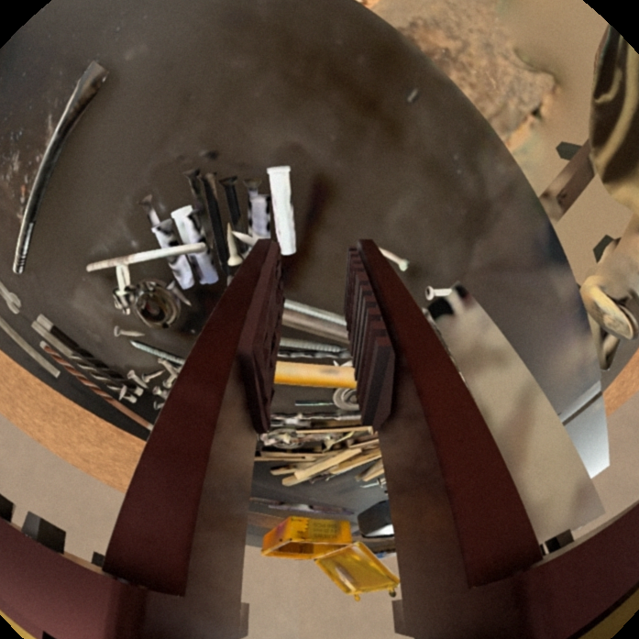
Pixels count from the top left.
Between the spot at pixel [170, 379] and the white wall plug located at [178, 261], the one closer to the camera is the white wall plug located at [178, 261].
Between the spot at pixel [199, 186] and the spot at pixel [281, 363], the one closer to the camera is the spot at pixel [199, 186].
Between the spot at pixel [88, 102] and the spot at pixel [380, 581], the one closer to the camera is the spot at pixel [88, 102].
